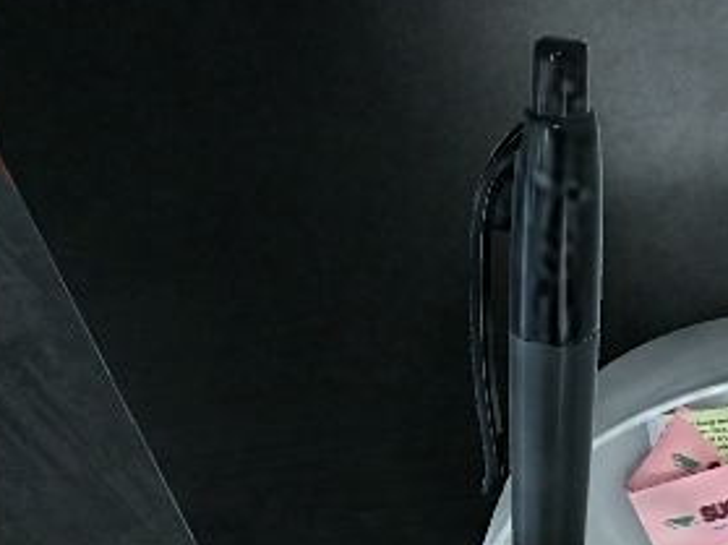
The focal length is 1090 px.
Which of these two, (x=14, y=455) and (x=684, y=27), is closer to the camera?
(x=684, y=27)

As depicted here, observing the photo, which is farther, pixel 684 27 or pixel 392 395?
pixel 392 395

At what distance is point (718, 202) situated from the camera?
11.43 inches

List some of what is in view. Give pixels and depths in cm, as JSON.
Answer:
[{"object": "pink sweetener packet", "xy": [695, 455], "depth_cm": 32.1}, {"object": "pen", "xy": [538, 165], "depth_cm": 11.2}]

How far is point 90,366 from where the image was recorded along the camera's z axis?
5.138 ft

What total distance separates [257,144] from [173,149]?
2.3cm

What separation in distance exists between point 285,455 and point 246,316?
0.051 metres

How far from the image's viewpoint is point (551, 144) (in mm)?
110

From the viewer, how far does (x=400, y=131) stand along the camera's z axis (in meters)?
0.289

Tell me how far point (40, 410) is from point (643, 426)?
55.52 inches

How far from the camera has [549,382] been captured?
0.396 feet

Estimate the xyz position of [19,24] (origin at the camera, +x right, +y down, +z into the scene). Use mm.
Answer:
(-87, -63, 284)

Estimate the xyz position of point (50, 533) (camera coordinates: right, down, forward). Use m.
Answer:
(-0.476, 0.398, 1.734)

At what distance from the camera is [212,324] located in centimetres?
32.4

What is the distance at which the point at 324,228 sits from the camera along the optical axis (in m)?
0.305

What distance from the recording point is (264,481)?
0.352 metres

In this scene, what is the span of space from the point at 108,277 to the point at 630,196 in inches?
5.90

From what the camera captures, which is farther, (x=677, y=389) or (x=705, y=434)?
(x=705, y=434)
